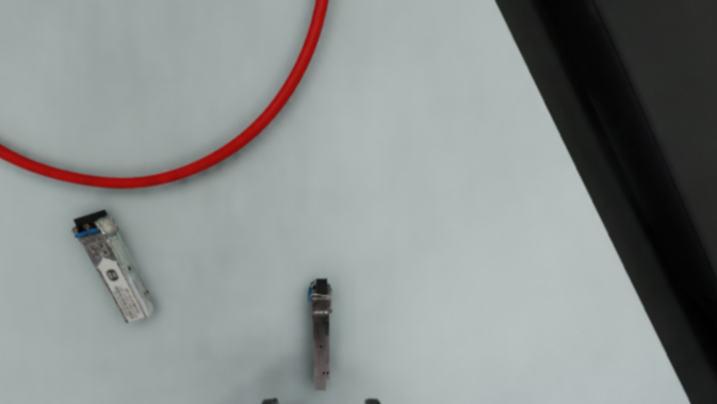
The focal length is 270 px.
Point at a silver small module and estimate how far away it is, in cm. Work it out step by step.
Location: (108, 240)
Edge pixels: (90, 222), (146, 317)
Size in pixels = sqrt((146 - 90)**2 + (317 - 222)**2) = 110 px
Actual size ~ 5.6 cm
Distance from the camera = focal length * actual size / size in pixels = 270 * 5.6 / 110 = 13.7 cm
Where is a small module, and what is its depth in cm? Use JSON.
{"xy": [323, 337], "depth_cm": 14.2}
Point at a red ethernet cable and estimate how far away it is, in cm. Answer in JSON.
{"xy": [216, 155], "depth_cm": 13.0}
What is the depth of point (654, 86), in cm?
12.8
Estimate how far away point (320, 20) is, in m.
0.119
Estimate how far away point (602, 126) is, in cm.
15.0
